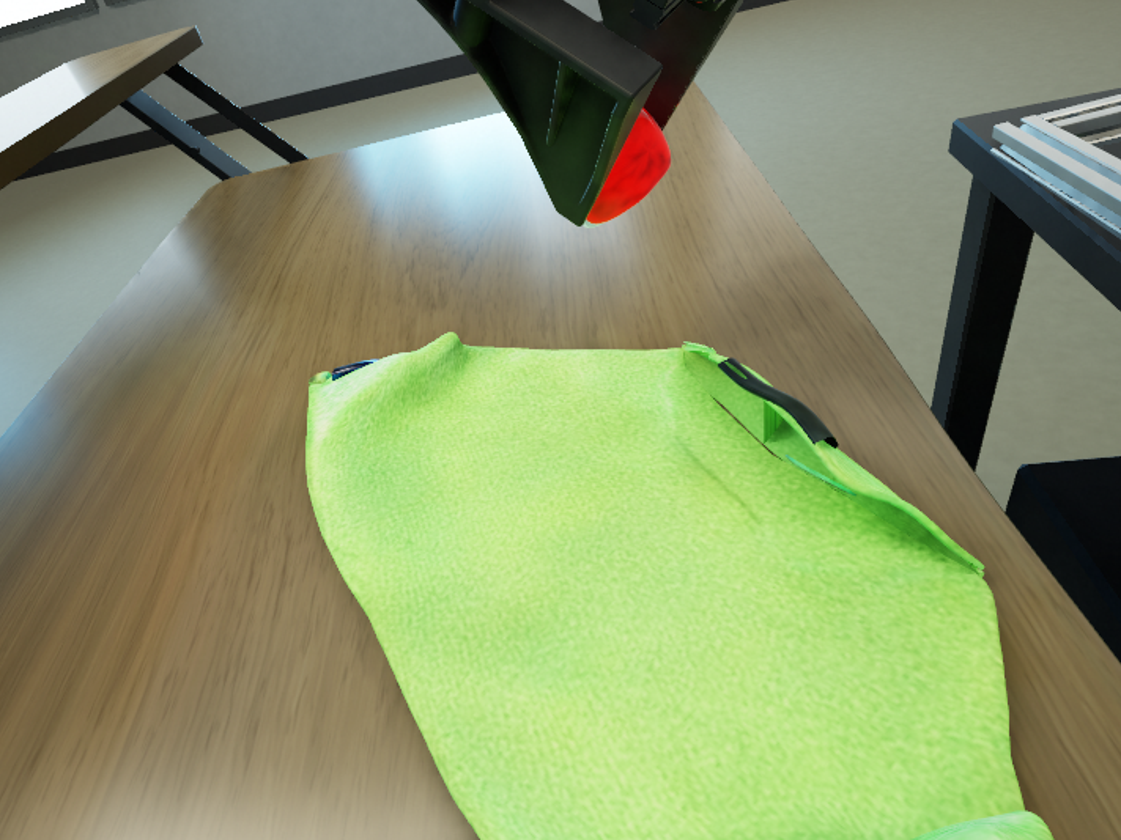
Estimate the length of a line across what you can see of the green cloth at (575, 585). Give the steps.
Actual span: about 18.9 cm
Edge pixels: (348, 585), (988, 585)
Apparent span = 988 - 348 = 640 px
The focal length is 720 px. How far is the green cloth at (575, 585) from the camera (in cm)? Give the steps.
Distance from the camera = focal length * actual span / apparent span = 720 * 18.9 / 640 = 21.3 cm
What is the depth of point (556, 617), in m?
0.22
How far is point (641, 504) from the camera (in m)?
0.24
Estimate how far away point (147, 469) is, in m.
0.33
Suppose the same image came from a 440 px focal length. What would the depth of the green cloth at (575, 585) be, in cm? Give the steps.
Distance from the camera = focal length * actual span / apparent span = 440 * 18.9 / 640 = 13.0 cm
